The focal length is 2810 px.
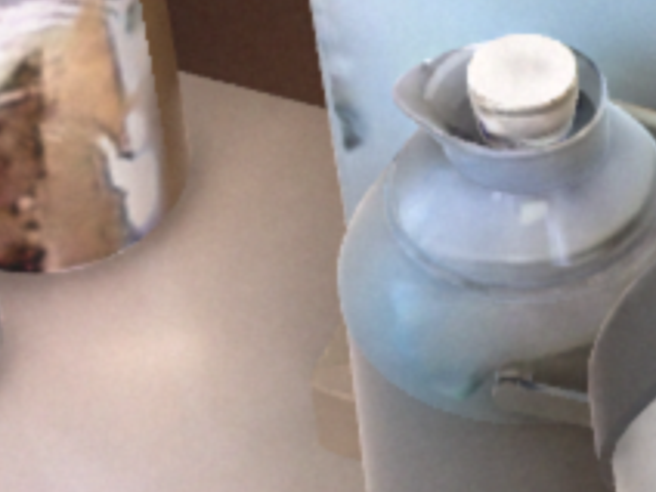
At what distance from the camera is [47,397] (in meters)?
1.459

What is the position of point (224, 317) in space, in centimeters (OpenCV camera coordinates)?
(-5.5, 3.8, 148.7)

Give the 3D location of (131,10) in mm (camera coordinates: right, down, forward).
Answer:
(-99, -119, 1425)

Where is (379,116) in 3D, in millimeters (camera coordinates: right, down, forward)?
(23, -59, 1267)

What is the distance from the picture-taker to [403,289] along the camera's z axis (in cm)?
107.5

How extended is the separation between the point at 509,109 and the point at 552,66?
2.7 cm

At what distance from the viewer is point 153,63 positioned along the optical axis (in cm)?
146.4

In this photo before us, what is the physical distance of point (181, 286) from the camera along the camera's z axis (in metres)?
1.505

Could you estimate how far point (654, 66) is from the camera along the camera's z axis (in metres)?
1.170

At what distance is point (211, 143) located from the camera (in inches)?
62.14

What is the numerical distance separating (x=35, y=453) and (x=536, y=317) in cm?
44.9

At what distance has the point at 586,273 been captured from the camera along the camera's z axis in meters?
1.050

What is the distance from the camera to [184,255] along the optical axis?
152.0cm

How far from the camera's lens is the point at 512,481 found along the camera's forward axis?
3.606ft

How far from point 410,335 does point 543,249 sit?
0.215 feet
